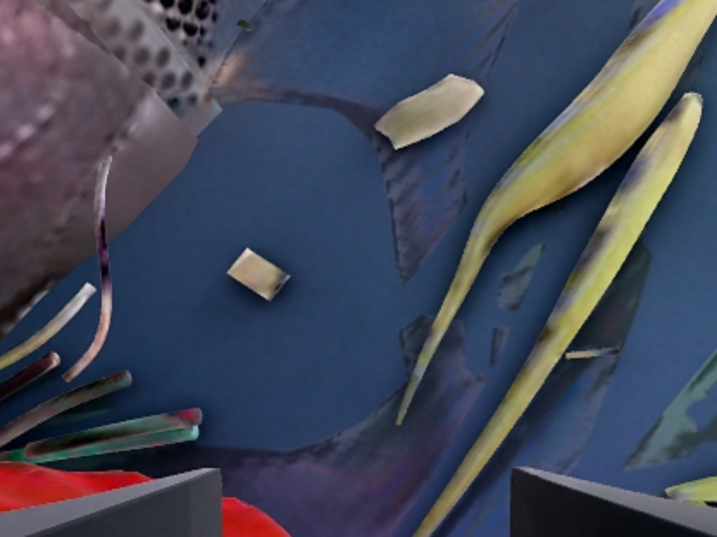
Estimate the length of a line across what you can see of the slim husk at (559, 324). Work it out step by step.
Real size ≈ 18.3 cm
Edge pixels: (439, 524), (699, 94)
Apparent size = √((699 - 439)² + (524 - 94)²) = 502 px
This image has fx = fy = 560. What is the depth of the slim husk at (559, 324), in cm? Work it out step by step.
Depth = focal length · real size / apparent size = 560 · 18.3 / 502 = 20.4 cm
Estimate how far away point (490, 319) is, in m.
0.212
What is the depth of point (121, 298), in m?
0.263
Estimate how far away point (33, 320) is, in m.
0.273
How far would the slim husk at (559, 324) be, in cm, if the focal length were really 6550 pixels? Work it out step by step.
Depth = focal length · real size / apparent size = 6550 · 18.3 / 502 = 238.8 cm
